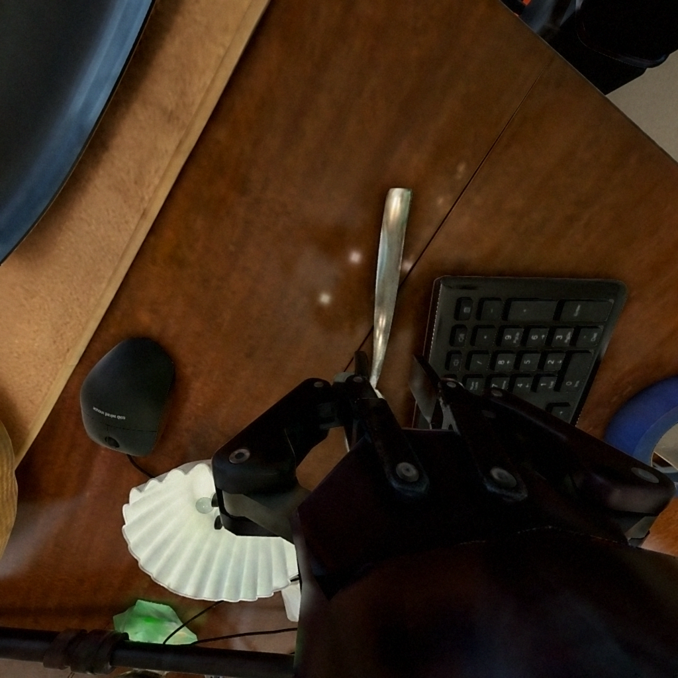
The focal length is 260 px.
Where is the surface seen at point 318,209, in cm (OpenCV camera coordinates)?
(-1.4, -8.7, 17.5)

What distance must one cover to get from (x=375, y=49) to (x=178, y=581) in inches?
16.68

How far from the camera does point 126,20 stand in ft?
0.424

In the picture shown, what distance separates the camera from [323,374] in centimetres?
21.7

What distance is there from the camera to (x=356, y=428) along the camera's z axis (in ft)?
0.328

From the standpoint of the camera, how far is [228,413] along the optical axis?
231 millimetres

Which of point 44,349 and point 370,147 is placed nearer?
point 370,147

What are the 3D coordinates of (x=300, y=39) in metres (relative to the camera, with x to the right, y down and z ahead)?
(-0.021, -0.168, 0.146)

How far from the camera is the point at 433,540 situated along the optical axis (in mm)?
58

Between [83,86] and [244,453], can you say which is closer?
[244,453]

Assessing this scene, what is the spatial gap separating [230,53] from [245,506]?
0.718ft

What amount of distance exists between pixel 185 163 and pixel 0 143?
3.86 inches

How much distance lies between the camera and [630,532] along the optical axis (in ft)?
0.240

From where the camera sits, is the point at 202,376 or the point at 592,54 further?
the point at 592,54

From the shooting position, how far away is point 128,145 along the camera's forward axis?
0.158m

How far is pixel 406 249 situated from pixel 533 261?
9.1cm

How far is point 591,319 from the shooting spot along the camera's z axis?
180 mm
